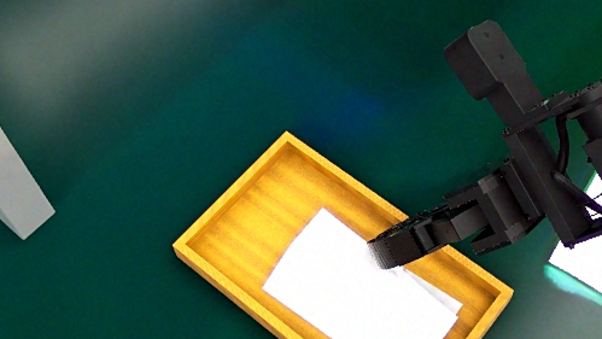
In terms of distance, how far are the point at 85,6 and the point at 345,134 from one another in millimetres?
343

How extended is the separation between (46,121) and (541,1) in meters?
0.557

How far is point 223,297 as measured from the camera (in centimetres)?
80.1

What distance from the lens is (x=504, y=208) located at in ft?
2.071

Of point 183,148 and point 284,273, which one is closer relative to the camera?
point 284,273

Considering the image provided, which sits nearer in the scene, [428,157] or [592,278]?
[592,278]

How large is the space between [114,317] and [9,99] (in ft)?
0.926

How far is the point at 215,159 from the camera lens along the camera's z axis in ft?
2.872

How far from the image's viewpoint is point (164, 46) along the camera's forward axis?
0.952m

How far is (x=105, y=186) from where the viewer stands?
867 millimetres

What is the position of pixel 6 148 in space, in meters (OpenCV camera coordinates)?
(-0.249, -0.018, 0.743)

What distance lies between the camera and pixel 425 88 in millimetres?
906

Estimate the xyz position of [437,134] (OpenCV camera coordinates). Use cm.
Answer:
(14.0, -3.6, 87.6)

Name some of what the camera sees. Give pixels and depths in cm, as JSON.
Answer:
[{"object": "white paper", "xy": [363, 299], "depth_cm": 76.2}, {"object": "wooden tray", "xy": [239, 296], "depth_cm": 77.4}]

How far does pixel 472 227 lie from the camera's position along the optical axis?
65.2 centimetres

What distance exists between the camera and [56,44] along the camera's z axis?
0.961 metres

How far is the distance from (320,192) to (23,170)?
27.3 cm

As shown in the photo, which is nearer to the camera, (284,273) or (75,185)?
(284,273)
